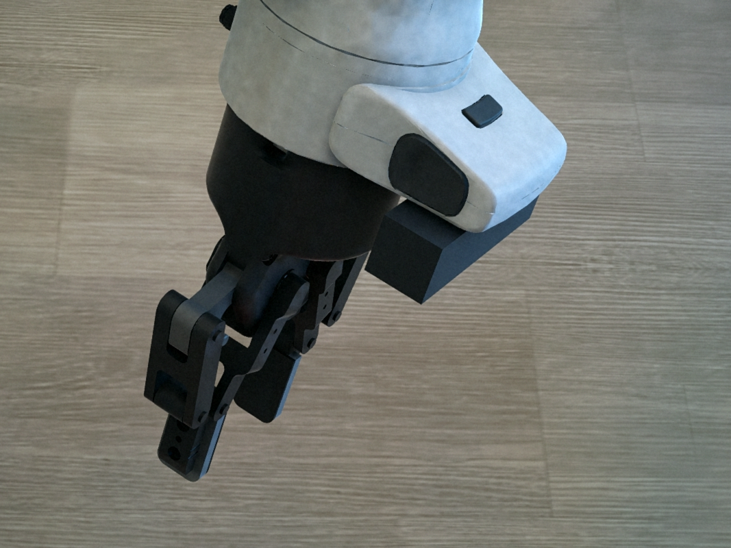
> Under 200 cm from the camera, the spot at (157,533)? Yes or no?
yes
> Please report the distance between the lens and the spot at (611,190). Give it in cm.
133.2 cm
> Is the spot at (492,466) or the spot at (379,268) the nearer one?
the spot at (379,268)
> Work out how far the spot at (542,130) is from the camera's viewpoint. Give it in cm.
71.8 cm
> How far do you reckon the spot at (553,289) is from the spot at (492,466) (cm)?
15.2 cm
